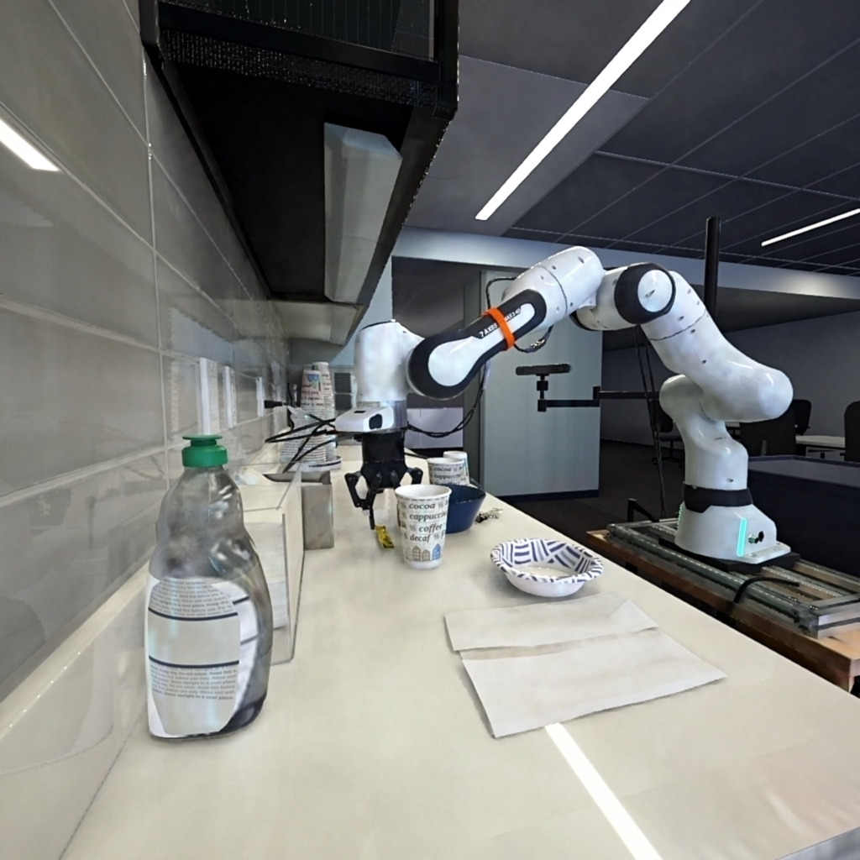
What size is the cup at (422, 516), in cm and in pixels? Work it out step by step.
True size ≈ 13.4 cm
Edge pixels: (422, 484), (422, 568)
Size in pixels = 568 − 484 = 84 px
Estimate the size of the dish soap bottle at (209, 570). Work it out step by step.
True size ≈ 22.8 cm
Edge pixels: (209, 435), (209, 737)
Size in pixels = 737 − 435 = 302 px
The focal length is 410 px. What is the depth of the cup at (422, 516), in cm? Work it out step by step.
Distance = focal length × true size ÷ size in pixels = 410 × 13.4 ÷ 84 = 65.4 cm
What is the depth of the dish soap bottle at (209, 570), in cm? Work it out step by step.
Distance = focal length × true size ÷ size in pixels = 410 × 22.8 ÷ 302 = 31.0 cm
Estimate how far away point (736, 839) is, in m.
0.240
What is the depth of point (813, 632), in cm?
65.3
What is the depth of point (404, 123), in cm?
55.3
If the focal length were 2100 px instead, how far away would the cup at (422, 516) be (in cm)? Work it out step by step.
Distance = focal length × true size ÷ size in pixels = 2100 × 13.4 ÷ 84 = 335.0 cm
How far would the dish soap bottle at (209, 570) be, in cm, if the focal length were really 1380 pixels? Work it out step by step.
Distance = focal length × true size ÷ size in pixels = 1380 × 22.8 ÷ 302 = 104.2 cm
